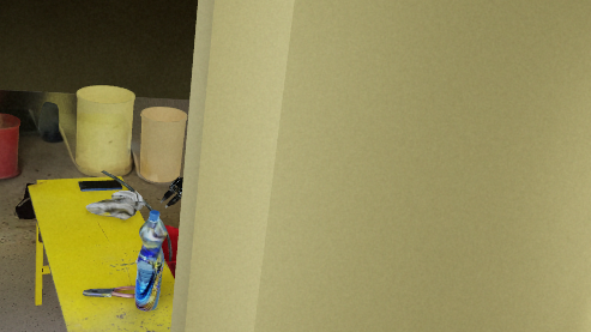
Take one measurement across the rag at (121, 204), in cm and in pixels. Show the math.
Real size ≈ 17.4 cm
Edges: (99, 215), (141, 196)
Size in the image = √((141 − 99)² + (215 − 196)²) = 46 px
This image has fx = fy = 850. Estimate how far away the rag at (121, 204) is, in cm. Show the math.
Distance from the camera = focal length × real size ÷ size in the image = 850 × 17.4 ÷ 46 = 321.5 cm
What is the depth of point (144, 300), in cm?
246.2
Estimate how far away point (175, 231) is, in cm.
352.0
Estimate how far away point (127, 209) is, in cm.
302.7
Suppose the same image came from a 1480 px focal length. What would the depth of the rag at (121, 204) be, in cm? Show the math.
Distance from the camera = focal length × real size ÷ size in the image = 1480 × 17.4 ÷ 46 = 559.8 cm
